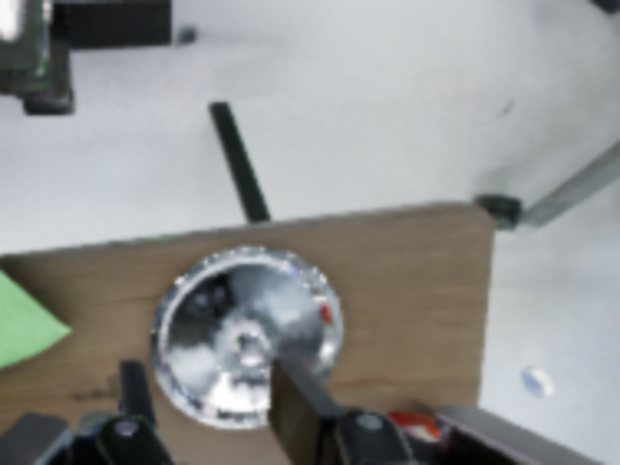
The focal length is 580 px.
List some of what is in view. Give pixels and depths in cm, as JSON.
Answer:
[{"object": "silver pot lid", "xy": [281, 311], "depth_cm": 30.3}]

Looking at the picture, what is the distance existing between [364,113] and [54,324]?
86.3cm

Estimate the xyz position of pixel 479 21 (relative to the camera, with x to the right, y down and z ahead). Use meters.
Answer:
(0.221, -0.313, 1.100)

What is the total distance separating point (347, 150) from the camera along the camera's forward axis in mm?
1064

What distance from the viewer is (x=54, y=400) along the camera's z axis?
271 mm

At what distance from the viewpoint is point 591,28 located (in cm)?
116.6

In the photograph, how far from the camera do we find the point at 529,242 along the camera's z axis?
1209mm

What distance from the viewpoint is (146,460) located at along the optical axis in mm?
104

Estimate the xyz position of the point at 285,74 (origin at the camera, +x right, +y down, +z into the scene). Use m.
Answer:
(-0.059, -0.244, 1.005)

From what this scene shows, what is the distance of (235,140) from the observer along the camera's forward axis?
0.90 meters

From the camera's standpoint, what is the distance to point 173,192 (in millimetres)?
972

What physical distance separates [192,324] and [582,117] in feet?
3.39

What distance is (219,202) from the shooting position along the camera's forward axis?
100.3 centimetres

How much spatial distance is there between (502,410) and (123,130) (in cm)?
88.1
